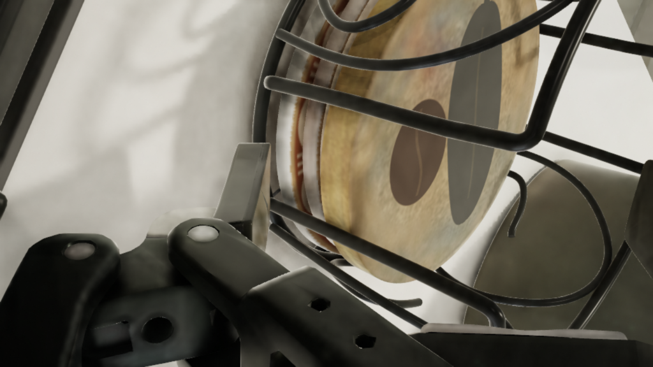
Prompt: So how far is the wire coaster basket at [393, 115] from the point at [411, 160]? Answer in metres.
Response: approx. 0.04 metres

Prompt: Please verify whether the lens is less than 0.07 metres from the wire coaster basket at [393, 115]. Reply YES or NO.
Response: NO

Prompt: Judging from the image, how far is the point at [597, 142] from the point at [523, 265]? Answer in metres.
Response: approx. 0.14 metres

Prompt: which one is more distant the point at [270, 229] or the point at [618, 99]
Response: the point at [618, 99]

